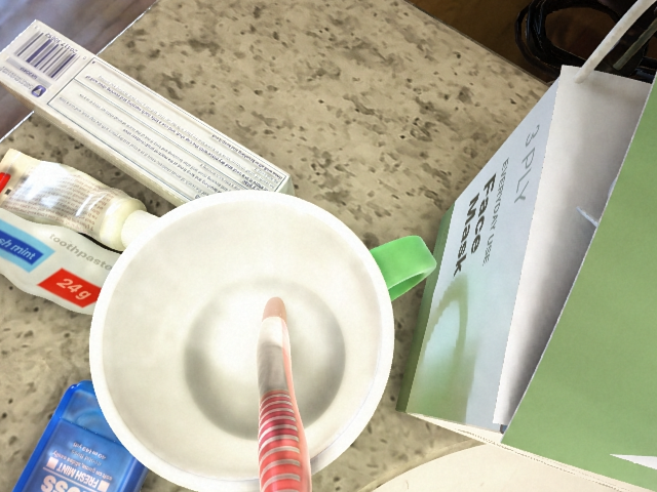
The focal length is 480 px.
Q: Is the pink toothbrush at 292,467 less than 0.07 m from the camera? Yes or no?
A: no
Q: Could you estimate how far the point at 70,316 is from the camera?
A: 0.202 m
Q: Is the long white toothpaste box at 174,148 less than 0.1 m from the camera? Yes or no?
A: no
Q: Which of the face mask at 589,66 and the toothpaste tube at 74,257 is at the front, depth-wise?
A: the face mask
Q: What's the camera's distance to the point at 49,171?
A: 0.214 m
